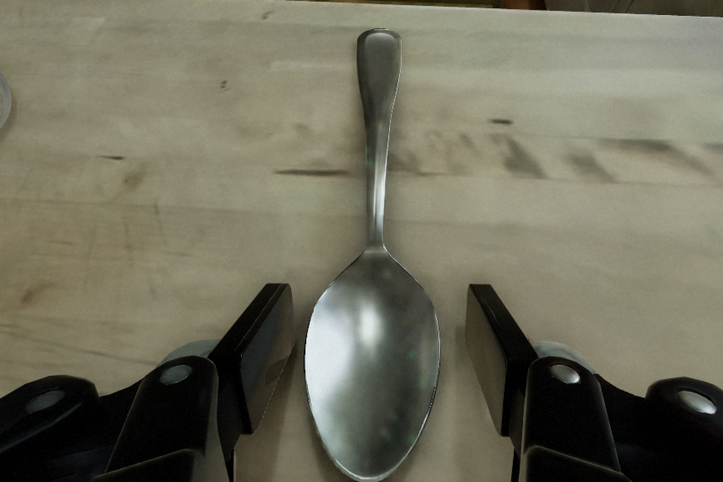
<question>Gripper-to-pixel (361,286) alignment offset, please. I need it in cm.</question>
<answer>left by 0.7 cm, up by 0.1 cm</answer>
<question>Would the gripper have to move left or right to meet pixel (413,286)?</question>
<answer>right</answer>
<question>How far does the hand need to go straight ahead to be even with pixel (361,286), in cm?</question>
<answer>0.9 cm</answer>
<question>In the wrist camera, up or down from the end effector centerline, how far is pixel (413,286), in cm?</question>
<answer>up by 0.2 cm</answer>
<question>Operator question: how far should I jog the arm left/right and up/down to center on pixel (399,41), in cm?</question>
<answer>right by 0.8 cm, up by 9.8 cm</answer>
